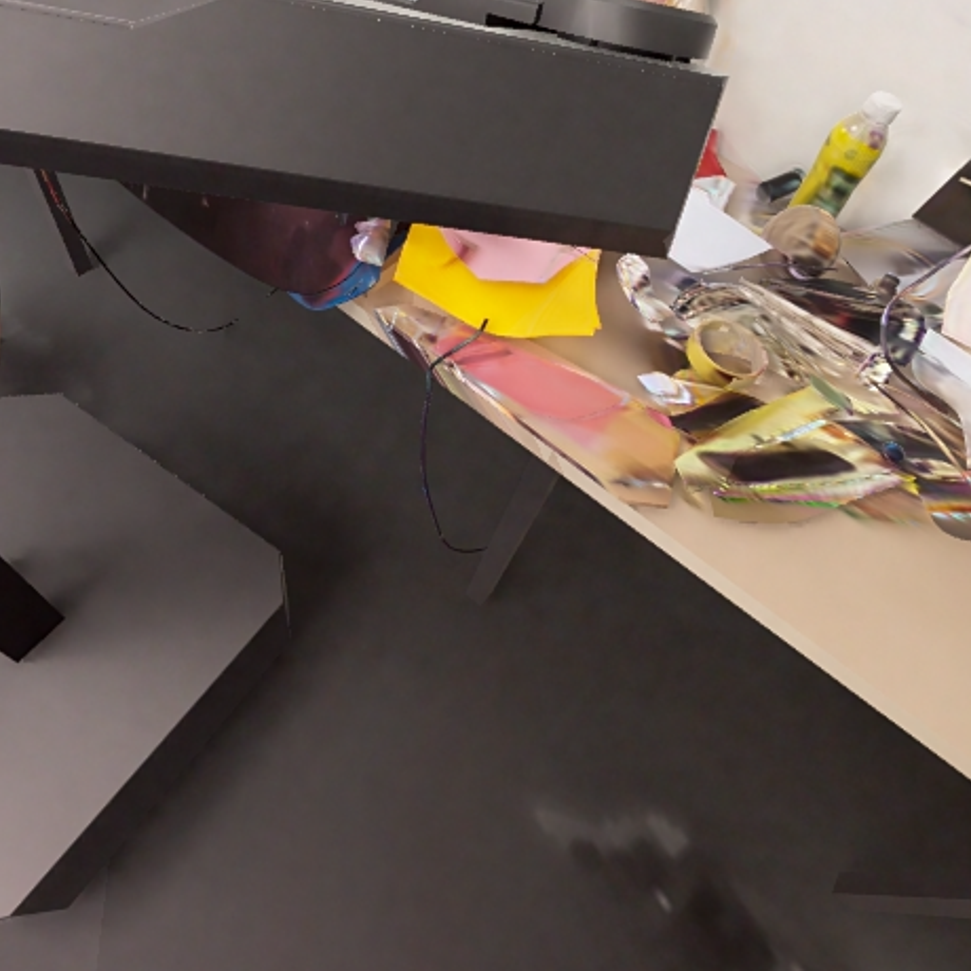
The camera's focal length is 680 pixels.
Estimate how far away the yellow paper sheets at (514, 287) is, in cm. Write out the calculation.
Real size: about 20.7 cm
Endpoints: (397, 270), (595, 299)
Size in pixels = sqrt((595 - 397)^2 + (299 - 270)^2) = 200 px
Distance from the camera = focal length * real size / size in pixels = 680 * 20.7 / 200 = 70.4 cm
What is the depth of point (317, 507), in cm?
141.4
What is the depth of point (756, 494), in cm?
68.0
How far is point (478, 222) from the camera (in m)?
0.33
